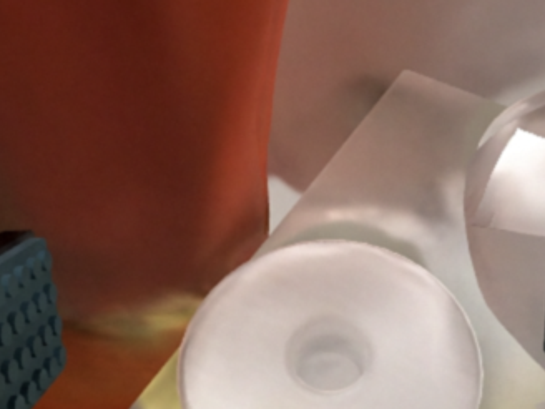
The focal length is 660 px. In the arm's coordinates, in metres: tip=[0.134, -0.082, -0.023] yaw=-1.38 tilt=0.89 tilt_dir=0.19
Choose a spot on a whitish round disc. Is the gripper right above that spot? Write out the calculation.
Whitish round disc: pixel (279, 333)
Going straight down, the gripper lands at: (310, 365)
Gap right in the picture: about -0.006 m
Gap up in the picture: about 0.001 m
Picture right, in the arm's axes = (cos(yaw), sin(yaw)) = (cos(-1.38), sin(-1.38)) = (0.190, -0.982)
Picture up, in the arm's axes = (-sin(yaw), cos(yaw)) = (0.982, 0.190)
Move = gap right * picture right + gap up * picture up = -0.006 * (0.190, -0.982) + 0.001 * (0.982, 0.190) = (0.000, 0.006) m
Target = tip + move = (0.134, -0.082) + (0.000, 0.006) = (0.134, -0.076) m
Length of the move = sqrt(0.000^2 + 0.006^2) = 0.006 m
Lined up (within 0.02 m)? 0.006 < 0.02, so yes
